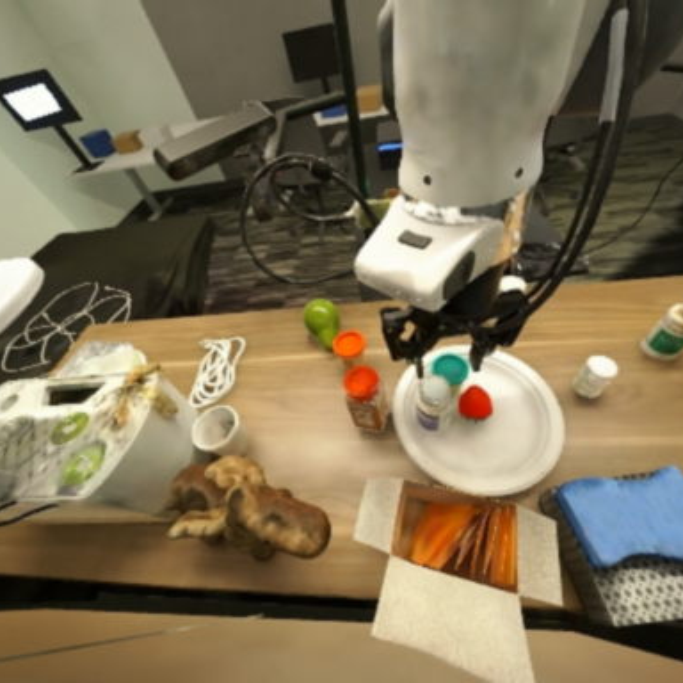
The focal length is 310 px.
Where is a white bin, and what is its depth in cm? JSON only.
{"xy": [105, 456], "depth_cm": 32.1}
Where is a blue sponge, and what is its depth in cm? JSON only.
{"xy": [682, 530], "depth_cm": 26.1}
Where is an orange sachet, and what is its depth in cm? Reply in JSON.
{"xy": [434, 518], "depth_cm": 34.0}
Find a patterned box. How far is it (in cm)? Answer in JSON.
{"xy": [600, 591], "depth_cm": 26.2}
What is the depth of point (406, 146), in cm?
18.2
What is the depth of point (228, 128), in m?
0.415
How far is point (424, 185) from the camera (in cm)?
18.1
